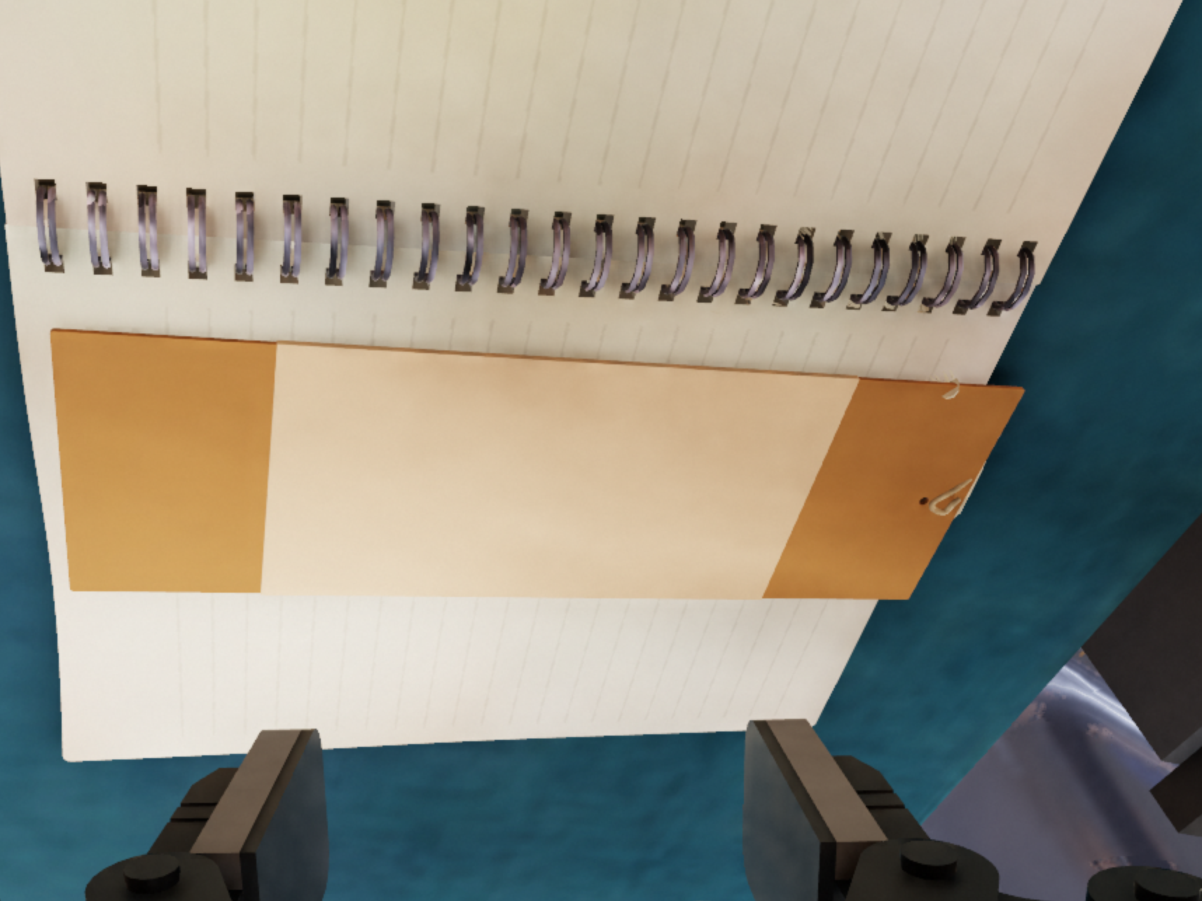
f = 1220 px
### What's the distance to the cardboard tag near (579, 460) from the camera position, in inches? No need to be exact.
About 11 inches.

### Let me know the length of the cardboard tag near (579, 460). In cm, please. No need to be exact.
That's around 21 centimetres.

